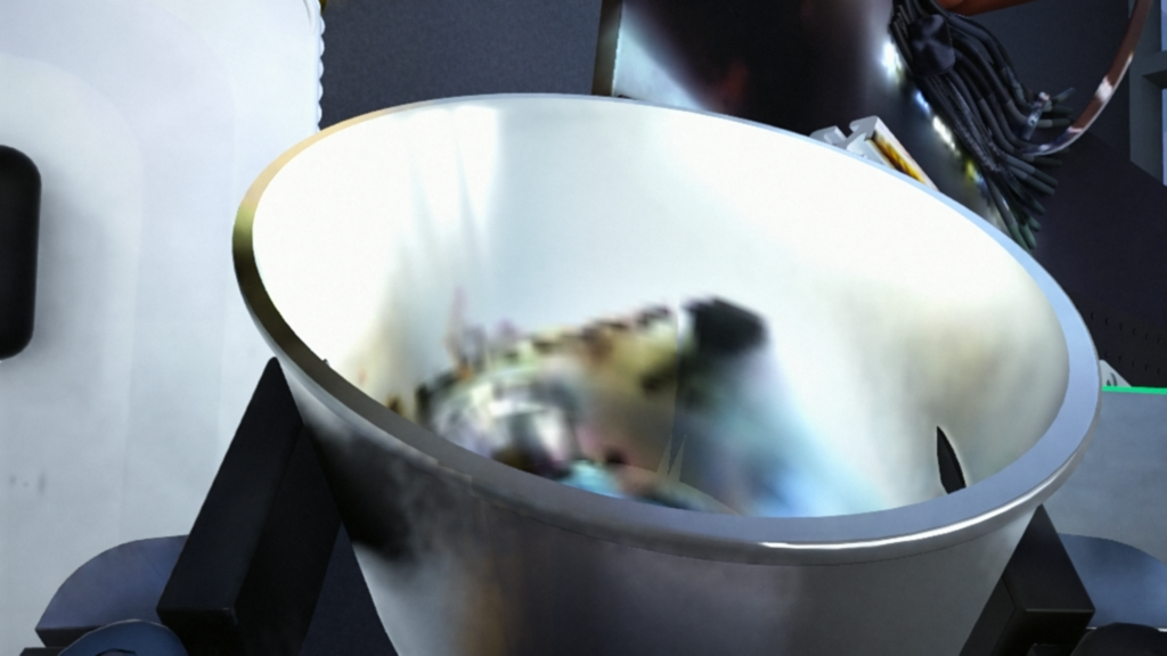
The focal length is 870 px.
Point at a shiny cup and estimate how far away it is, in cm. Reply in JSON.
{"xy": [726, 296], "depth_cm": 12.4}
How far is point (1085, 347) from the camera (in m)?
0.07
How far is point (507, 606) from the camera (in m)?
0.07
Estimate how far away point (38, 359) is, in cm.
19.7
